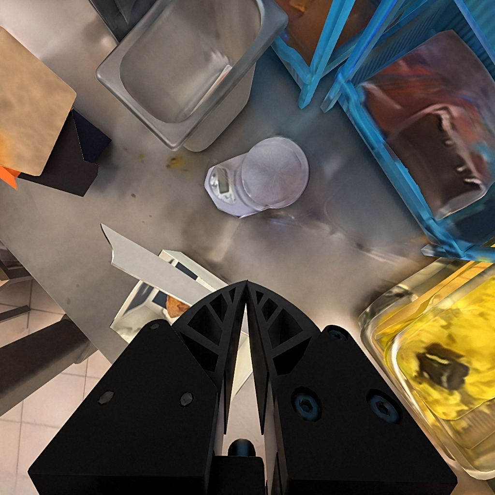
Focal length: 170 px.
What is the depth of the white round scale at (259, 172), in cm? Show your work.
Physical size ≈ 14.7 cm
Opposite edges: (215, 204), (306, 156)
Apparent size = sqrt((306 - 215)^2 + (204 - 156)^2) = 103 px
Distance from the camera = focal length * physical size / apparent size = 170 * 14.7 / 103 = 24.3 cm
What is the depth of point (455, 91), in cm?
21.7
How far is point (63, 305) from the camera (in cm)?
28.8
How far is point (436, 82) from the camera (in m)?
0.219
